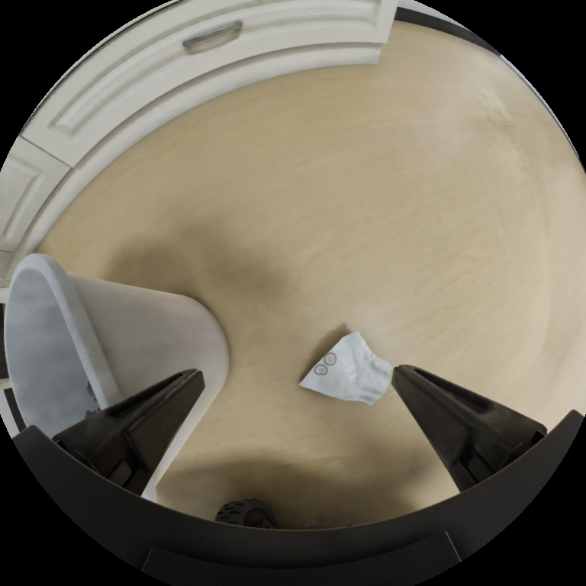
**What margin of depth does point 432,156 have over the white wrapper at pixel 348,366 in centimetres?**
4.4 cm.

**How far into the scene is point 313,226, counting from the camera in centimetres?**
30.6 cm.

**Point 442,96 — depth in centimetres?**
31.0 cm.

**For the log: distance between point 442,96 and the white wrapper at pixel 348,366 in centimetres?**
70.1 cm.

